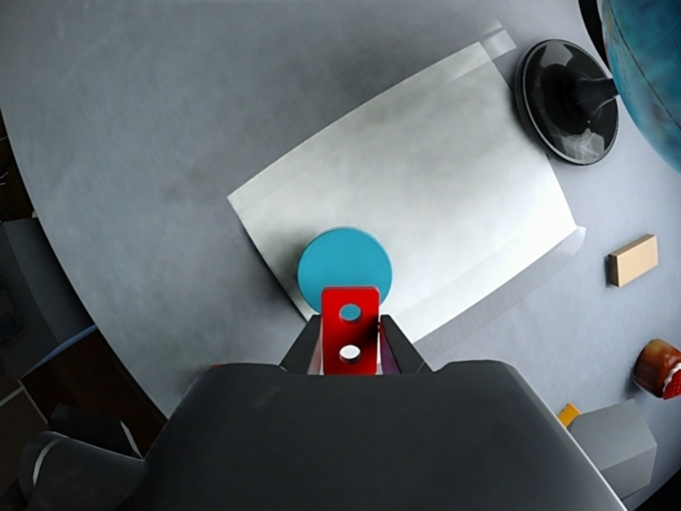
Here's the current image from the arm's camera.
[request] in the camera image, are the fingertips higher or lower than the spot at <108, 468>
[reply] higher
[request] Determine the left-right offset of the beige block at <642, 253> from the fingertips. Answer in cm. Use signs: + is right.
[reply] 25.2
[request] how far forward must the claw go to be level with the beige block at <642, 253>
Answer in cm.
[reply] 6.5
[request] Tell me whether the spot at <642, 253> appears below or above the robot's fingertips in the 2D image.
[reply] above
